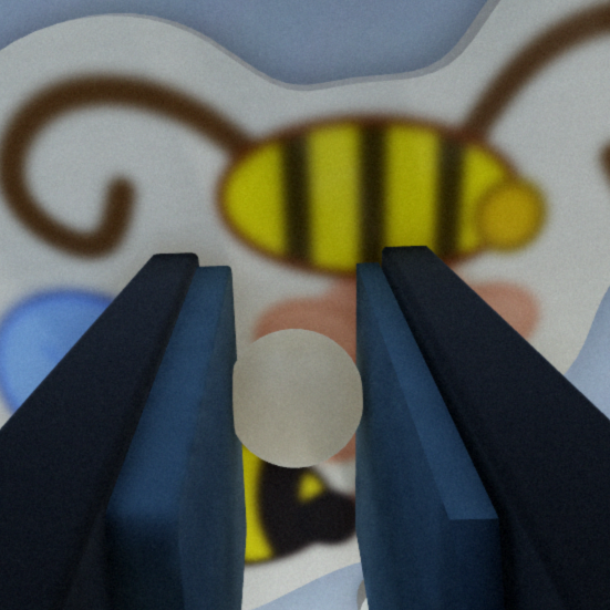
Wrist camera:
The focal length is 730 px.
how far away is the spot at pixel [195, 260] from the spot at pixel [383, 407]
(in inches) -> roughly 1 inch
i need the depth for the spot at pixel [517, 576]
(in inches) -> roughly 1 inch
In this image, is the spot at pixel [282, 541] over 2 inches away from the camera? True or false? -> true
Please tell me the depth of the spot at pixel [383, 407] as seen from the camera. (in inches) -> roughly 2 inches
